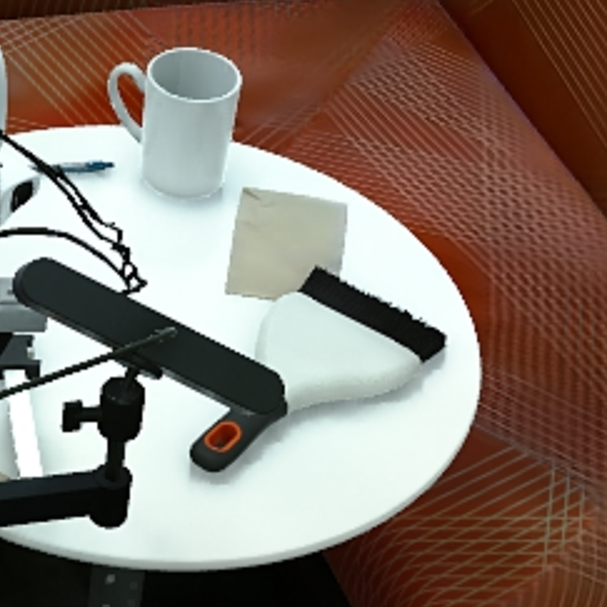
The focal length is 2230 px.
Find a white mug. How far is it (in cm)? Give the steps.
Location: (178, 91)
Edge pixels: (165, 52), (205, 197)
Size in the image = √((205 − 165)² + (197 − 52)²) = 150 px
True size ≈ 14.4 cm
Depth = focal length × true size / size in the image = 2230 × 14.4 / 150 = 214.1 cm
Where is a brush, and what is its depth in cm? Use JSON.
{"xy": [343, 358], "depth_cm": 196.8}
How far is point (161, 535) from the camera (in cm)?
181.4
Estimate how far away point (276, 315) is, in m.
2.00
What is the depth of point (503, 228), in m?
2.68
